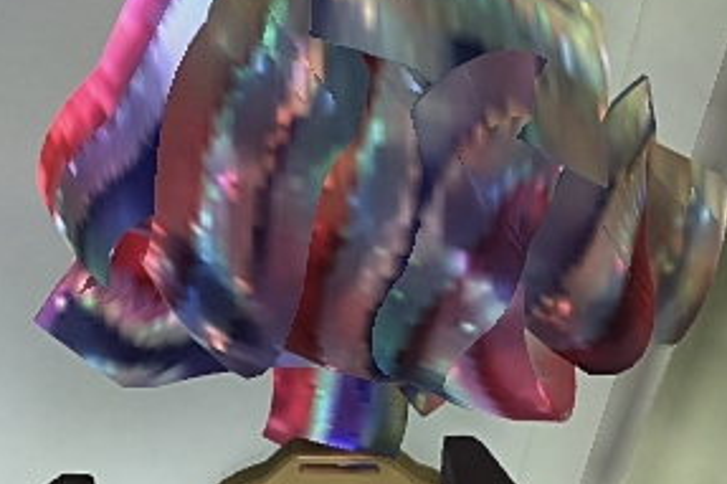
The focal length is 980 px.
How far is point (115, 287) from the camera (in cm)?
8.6
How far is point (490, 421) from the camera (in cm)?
11.9
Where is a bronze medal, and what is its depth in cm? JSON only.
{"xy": [366, 201], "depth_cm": 6.2}
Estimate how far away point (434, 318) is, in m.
0.06
